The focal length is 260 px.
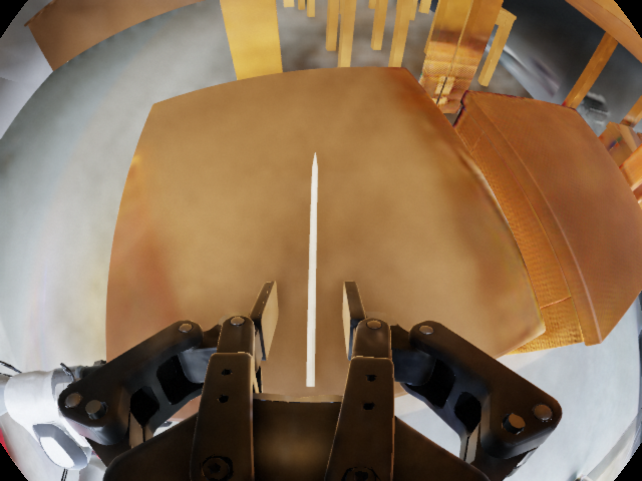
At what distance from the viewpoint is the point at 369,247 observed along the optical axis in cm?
15.2

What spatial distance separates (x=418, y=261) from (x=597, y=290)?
189mm

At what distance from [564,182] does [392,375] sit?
280 millimetres

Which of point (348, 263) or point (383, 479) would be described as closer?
point (383, 479)

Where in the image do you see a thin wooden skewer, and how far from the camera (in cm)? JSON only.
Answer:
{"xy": [313, 259], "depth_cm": 14.4}

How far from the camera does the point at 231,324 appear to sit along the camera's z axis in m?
0.084

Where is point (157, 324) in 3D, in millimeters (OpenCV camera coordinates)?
(-97, 50, 130)

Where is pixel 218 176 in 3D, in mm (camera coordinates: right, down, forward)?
(-74, -46, 174)

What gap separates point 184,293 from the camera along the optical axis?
0.139 m

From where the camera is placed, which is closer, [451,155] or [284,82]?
[451,155]

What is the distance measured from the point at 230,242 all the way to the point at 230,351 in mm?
93

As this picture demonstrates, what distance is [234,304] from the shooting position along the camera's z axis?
137 mm

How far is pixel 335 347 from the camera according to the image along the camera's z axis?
0.128 m

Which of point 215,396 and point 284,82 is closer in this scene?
point 215,396

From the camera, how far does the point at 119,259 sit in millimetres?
147

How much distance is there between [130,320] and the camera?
0.130 metres

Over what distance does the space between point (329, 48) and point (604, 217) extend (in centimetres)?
135.2

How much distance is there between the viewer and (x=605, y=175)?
0.643ft
